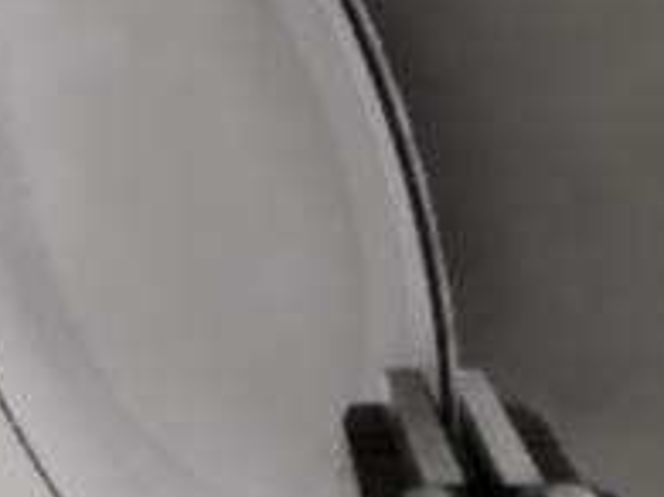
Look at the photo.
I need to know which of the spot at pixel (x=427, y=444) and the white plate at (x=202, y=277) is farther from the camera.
the white plate at (x=202, y=277)
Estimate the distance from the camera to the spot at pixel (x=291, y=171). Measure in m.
The spot at pixel (x=291, y=171) sits about 0.183 meters away.
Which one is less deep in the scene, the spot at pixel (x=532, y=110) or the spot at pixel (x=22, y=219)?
It looks like the spot at pixel (x=532, y=110) is nearer.
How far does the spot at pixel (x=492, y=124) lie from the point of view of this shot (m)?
Around 0.175 meters.
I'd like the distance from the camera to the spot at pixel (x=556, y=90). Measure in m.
Roughly 0.165 meters from the viewpoint.
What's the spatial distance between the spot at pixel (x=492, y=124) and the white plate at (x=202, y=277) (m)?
Around 0.070 meters, point to point.
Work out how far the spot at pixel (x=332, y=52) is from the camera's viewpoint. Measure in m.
Depth: 0.162 meters.
